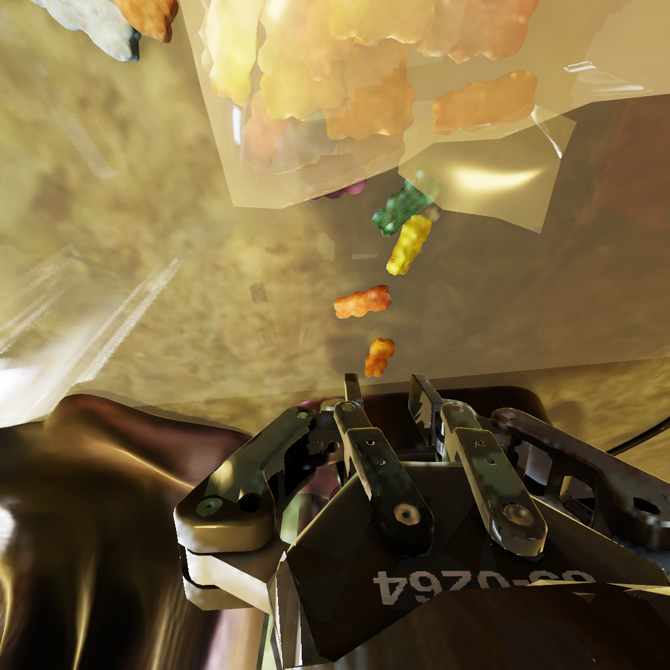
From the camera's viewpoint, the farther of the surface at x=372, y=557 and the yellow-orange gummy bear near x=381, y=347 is the yellow-orange gummy bear near x=381, y=347.
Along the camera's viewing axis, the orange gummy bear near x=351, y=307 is 15.2 cm out.
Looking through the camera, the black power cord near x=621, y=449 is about 26.0 cm away.
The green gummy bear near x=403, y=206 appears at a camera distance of 12.0 cm.
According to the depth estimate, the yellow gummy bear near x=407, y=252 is 13.0 cm from the camera.
